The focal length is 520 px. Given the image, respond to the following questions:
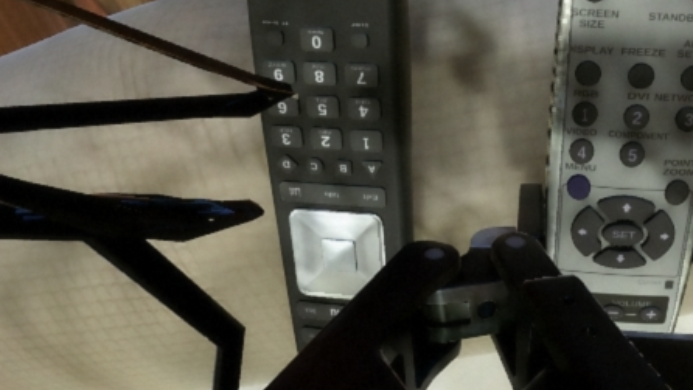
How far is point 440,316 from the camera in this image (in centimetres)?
11.6

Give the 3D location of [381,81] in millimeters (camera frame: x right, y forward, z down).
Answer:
(14, 158, -33)

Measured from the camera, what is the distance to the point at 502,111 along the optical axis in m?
0.17

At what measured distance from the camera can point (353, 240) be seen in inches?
7.08

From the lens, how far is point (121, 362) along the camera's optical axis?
0.28m

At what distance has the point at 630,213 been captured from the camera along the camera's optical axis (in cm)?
12.9

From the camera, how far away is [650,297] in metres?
0.14

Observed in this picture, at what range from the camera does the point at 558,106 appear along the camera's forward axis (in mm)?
131

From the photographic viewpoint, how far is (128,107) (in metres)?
0.07

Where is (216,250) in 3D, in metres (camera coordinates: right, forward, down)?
(-0.043, 0.231, 0.023)

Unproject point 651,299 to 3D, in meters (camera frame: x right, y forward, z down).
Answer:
(0.094, 0.138, 0.033)

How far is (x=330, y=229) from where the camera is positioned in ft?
0.60
